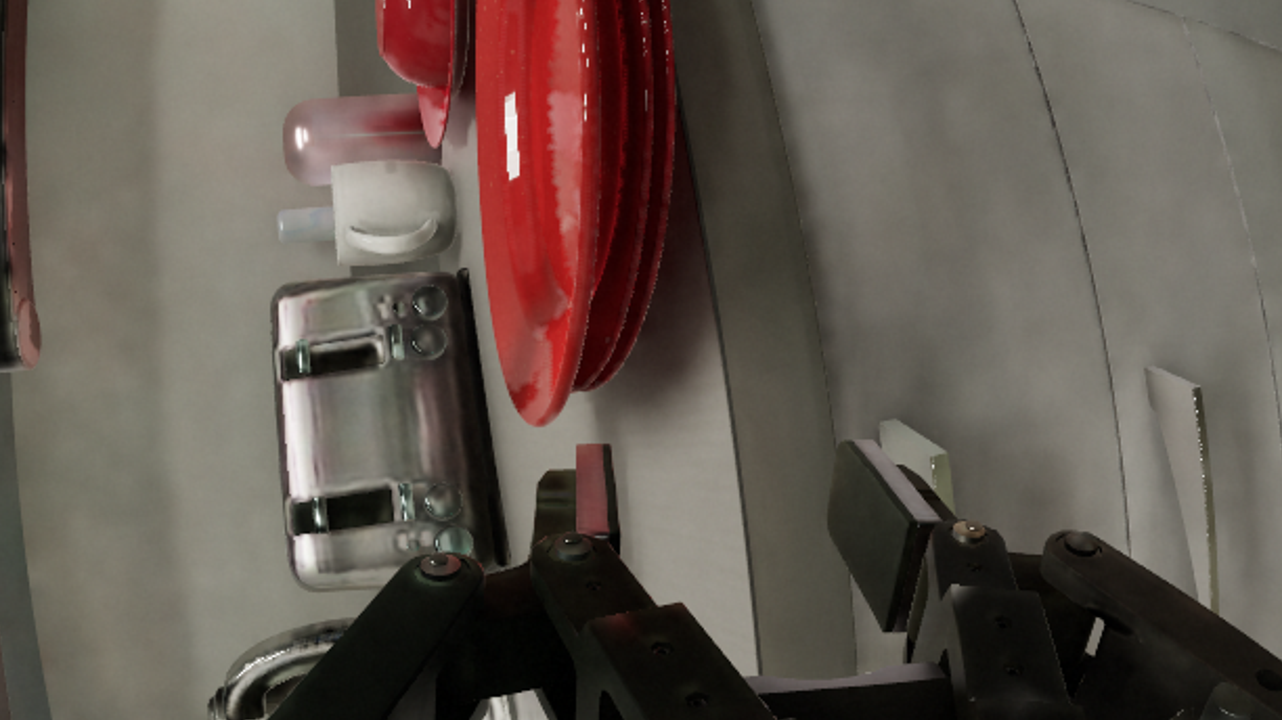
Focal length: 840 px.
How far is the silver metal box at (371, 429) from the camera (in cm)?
69.6
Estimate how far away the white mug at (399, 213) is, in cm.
76.5
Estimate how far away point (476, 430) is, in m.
0.685
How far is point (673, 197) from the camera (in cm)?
29.3
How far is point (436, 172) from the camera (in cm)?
76.1
